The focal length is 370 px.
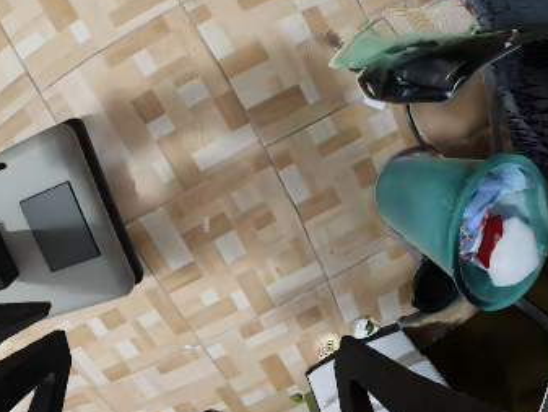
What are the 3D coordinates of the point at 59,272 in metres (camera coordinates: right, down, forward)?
(-0.532, 0.162, 0.792)

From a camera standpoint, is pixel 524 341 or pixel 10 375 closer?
pixel 10 375

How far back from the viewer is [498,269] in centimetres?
71.8

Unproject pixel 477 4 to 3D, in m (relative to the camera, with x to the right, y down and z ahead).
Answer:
(0.695, -0.658, 0.967)

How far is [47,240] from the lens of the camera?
0.760 metres

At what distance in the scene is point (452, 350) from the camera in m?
1.253

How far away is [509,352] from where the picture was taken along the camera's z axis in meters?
1.100

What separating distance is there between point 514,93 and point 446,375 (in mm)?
1006

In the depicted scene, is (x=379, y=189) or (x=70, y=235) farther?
(x=379, y=189)

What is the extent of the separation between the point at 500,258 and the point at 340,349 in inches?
30.24

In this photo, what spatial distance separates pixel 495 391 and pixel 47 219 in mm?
1462

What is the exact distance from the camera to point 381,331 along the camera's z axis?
48.55 inches

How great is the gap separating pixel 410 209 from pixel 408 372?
861 millimetres

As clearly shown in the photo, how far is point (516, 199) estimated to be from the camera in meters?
0.814

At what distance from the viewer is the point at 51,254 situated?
2.526 feet

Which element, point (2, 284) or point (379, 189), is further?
point (379, 189)

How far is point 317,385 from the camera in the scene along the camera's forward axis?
3.754ft
